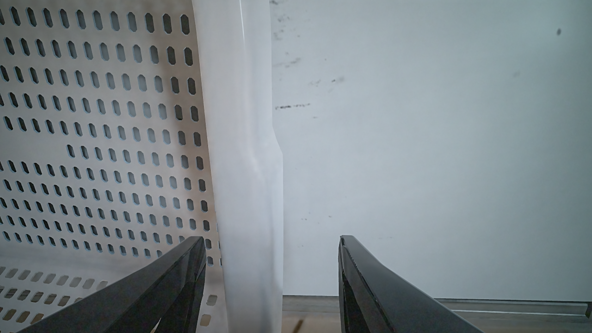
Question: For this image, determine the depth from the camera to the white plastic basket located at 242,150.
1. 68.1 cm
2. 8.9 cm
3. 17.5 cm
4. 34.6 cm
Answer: 2

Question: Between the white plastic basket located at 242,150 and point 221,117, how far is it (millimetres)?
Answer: 10 mm

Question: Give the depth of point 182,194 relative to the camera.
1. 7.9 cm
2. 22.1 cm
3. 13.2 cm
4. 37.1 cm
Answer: 2

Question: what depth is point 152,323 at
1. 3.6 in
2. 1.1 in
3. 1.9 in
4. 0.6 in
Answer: 1

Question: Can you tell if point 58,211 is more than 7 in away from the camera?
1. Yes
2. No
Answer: 1

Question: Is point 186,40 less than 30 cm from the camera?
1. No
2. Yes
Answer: 2

